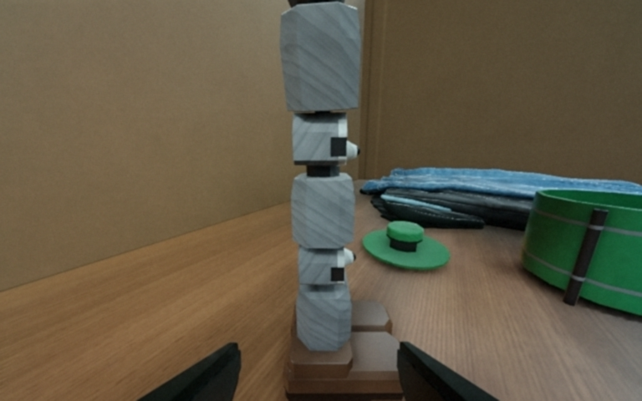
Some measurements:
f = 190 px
In the left-right direction, the light blue cloth @ [430, 206] is displaced from the claw by 18.9 cm to the right.
To center on the spot at pixel [517, 235], the arm must translate right.
Measured from the fingertips, the hat @ [384, 244] is 18.1 cm away.
The raccoon @ [319, 278] sits 2.8 cm from the gripper's fingertips.
The lateral correction needed for the spot at pixel [461, 278] is to the right.
Measured at the fingertips, my distance to the blue jeans @ [427, 182] is 42.7 cm.
The forward distance from the fingertips along the gripper's pointing direction to the light blue cloth @ [430, 206] is 26.6 cm.
In the eye-in-hand camera, the up/down gap between the gripper's aim and the light blue cloth @ [430, 206] is 2.9 cm up.
